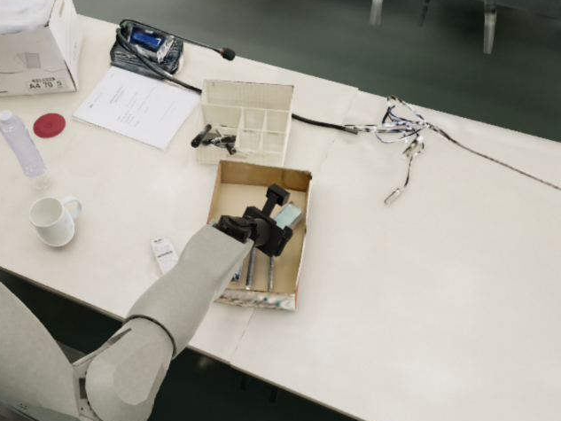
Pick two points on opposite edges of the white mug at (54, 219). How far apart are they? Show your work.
Real span ~ 11.2 cm
Edge pixels: (54, 197), (56, 246)
Span in the image = sqrt((56 - 54)**2 + (246 - 197)**2) = 49 px
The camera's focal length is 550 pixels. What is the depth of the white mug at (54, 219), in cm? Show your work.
Distance = focal length * real span / span in the image = 550 * 11.2 / 49 = 125.7 cm
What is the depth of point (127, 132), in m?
1.469
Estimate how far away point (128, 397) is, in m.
0.699
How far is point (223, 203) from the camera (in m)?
1.337
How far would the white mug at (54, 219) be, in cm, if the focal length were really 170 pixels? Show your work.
Distance = focal length * real span / span in the image = 170 * 11.2 / 49 = 38.9 cm
